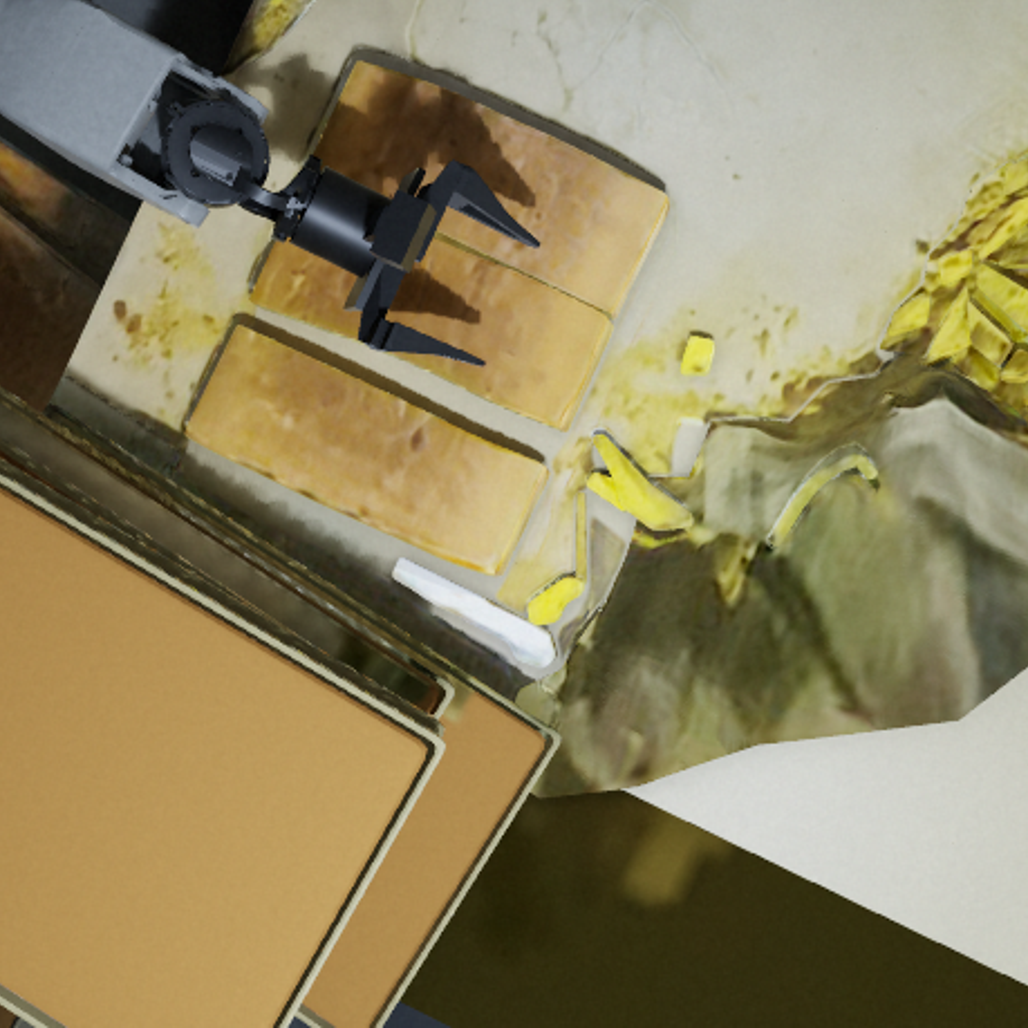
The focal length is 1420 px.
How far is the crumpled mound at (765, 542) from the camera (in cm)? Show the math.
Actual size ~ 25.1 cm
Edge pixels: (722, 421), (835, 736)
Size in pixels = sqrt((835 - 722)**2 + (736 - 421)**2) = 335 px
Distance from the camera = focal length * actual size / size in pixels = 1420 * 25.1 / 335 = 106.4 cm
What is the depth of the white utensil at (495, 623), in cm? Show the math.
Actual size ~ 14.5 cm
Edge pixels: (394, 568), (555, 657)
Size in pixels = sqrt((555 - 394)**2 + (657 - 568)**2) = 184 px
Distance from the camera = focal length * actual size / size in pixels = 1420 * 14.5 / 184 = 111.9 cm
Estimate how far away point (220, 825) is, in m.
0.848
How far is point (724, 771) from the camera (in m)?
1.091
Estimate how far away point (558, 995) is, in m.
1.095
